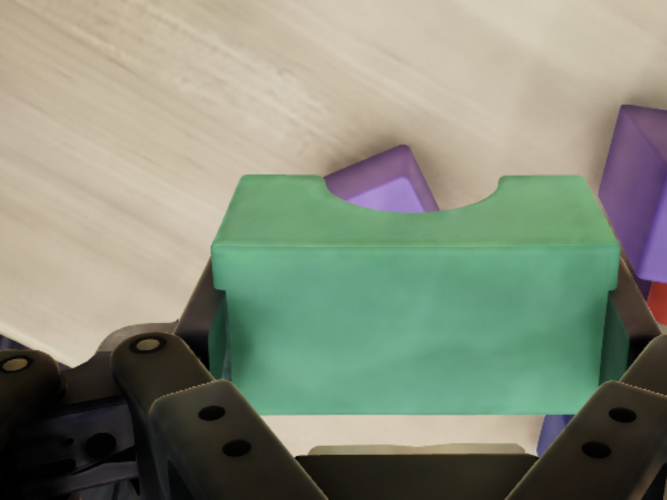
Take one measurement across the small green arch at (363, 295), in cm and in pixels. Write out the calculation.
Physical size ≈ 7.0 cm
Endpoints: (226, 295), (607, 295)
Size in the image = 607 - 226 = 381 px
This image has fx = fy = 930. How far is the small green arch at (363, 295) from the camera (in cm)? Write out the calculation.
Distance = focal length · physical size / size in the image = 930 · 7.0 / 381 = 17.1 cm
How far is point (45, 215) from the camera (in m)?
0.361
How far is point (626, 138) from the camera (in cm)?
32.6
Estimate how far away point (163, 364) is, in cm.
14.2
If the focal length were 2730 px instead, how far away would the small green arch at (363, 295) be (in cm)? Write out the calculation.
Distance = focal length · physical size / size in the image = 2730 · 7.0 / 381 = 50.2 cm
